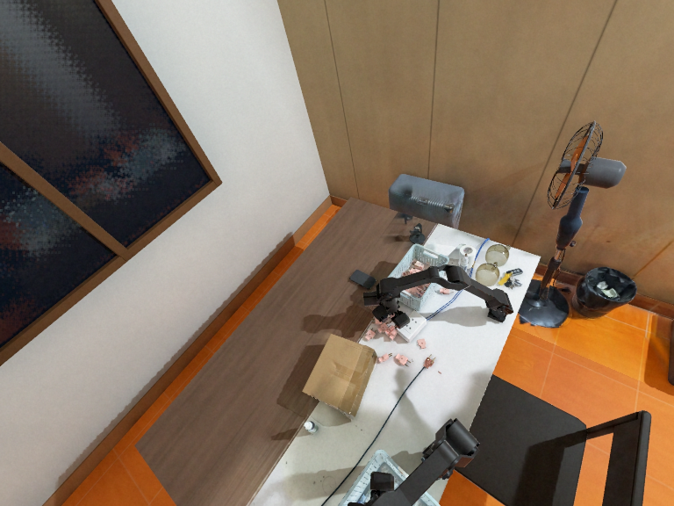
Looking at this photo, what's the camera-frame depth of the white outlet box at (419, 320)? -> about 4.1 feet
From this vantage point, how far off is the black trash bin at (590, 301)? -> about 5.7 feet
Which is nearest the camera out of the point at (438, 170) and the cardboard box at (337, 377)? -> the cardboard box at (337, 377)
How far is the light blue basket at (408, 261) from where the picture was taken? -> about 4.6 feet
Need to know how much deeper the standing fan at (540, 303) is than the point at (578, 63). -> about 2.3 feet
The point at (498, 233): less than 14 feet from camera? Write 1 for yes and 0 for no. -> 1
